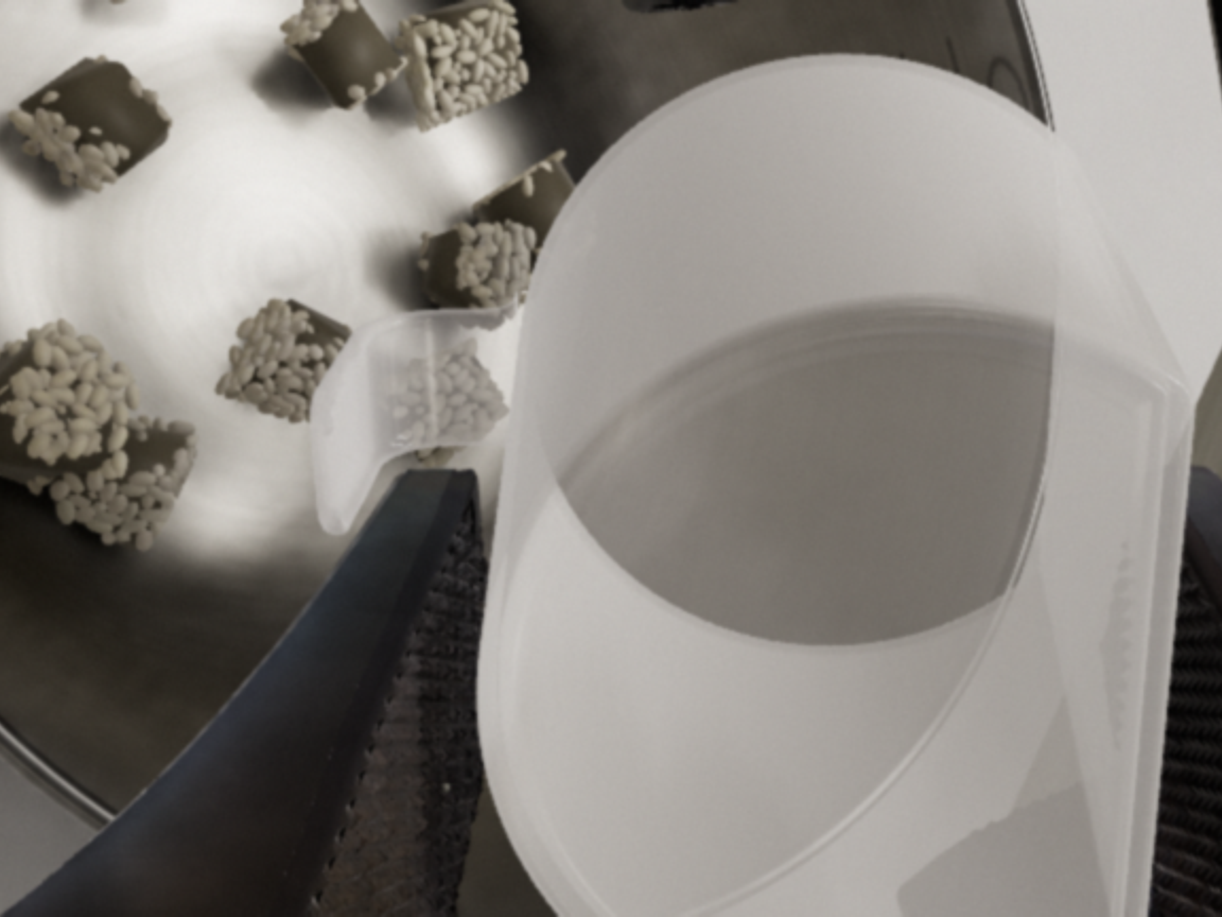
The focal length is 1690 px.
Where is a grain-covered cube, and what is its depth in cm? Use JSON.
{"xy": [338, 26], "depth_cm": 29.3}
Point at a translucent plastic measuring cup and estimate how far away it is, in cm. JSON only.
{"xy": [828, 682], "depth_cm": 11.6}
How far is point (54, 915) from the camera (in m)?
0.09
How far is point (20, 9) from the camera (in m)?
0.27
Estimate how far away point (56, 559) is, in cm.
26.4
